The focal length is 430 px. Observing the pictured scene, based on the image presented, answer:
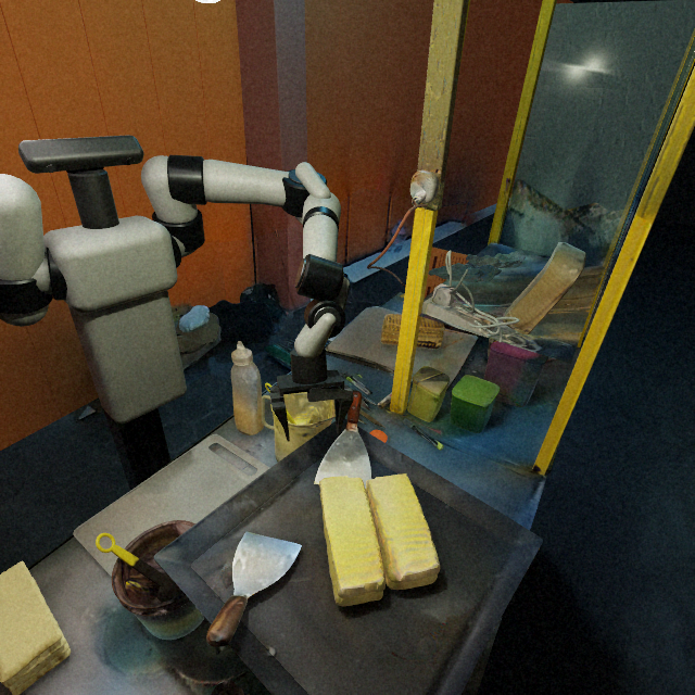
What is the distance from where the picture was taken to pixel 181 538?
61.6 centimetres

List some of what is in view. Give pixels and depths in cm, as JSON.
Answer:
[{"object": "green plastic container", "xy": [469, 412], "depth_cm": 102.6}, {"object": "beige curved block", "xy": [566, 270], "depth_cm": 82.1}, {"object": "squeeze bottle", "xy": [248, 392], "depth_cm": 94.6}, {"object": "yellow block", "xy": [354, 513], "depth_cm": 63.9}, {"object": "metal scraper", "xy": [265, 559], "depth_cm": 60.4}]

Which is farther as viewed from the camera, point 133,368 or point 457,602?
point 133,368

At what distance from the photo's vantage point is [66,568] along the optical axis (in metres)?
0.73

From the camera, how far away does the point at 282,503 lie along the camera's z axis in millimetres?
702

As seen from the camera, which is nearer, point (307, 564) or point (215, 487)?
point (307, 564)

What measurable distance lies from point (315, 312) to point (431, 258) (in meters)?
0.97

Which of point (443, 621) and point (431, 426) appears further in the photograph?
point (431, 426)

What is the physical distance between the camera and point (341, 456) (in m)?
0.78

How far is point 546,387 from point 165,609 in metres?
1.06

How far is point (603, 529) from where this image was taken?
1897 millimetres

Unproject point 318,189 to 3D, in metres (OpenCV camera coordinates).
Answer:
(-0.052, -0.283, 0.773)

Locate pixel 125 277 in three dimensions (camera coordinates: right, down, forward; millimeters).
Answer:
(-397, -125, 773)

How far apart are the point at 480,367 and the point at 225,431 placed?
29.70 inches

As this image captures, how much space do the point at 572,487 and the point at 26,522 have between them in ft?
7.74

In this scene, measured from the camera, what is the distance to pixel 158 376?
0.94m

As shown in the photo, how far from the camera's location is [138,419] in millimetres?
1086

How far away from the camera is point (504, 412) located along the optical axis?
1125mm
